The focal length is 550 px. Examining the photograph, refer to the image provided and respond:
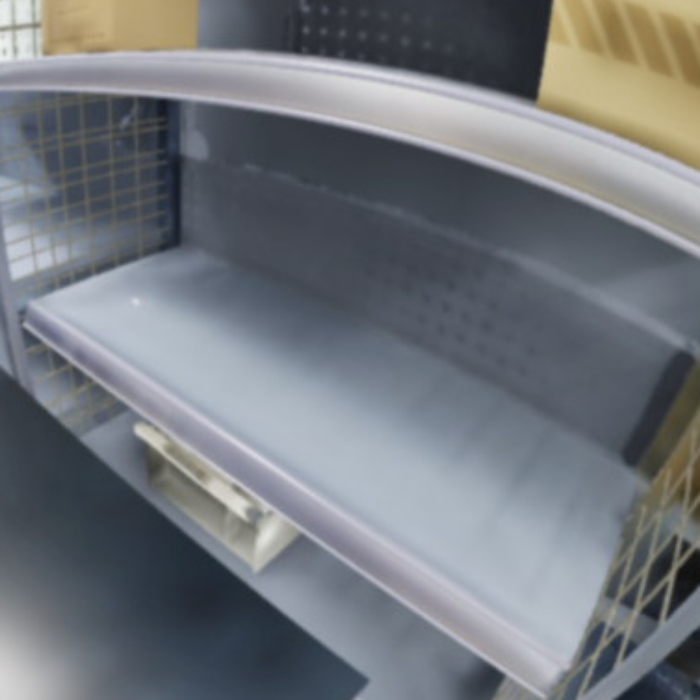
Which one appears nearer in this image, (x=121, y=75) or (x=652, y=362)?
(x=121, y=75)

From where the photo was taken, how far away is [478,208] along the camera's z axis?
0.529m

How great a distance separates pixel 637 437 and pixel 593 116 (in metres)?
0.373

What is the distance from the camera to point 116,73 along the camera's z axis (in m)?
0.355

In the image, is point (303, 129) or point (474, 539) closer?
point (474, 539)

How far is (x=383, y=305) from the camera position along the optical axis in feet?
2.091

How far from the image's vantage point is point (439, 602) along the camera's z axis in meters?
0.367

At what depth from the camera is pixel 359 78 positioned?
0.268 metres

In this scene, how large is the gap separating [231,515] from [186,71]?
0.501 m

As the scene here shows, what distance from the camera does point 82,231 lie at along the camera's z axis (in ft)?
2.766

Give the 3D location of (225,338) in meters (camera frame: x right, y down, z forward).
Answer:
(-0.136, -0.013, 0.593)

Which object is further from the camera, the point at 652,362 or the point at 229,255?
the point at 229,255

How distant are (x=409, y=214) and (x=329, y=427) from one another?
244 mm

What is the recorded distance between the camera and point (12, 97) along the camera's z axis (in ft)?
3.278

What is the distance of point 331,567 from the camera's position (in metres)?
0.657

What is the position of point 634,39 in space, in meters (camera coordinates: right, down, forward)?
(0.139, -0.149, 0.212)

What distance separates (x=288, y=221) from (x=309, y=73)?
0.392 m

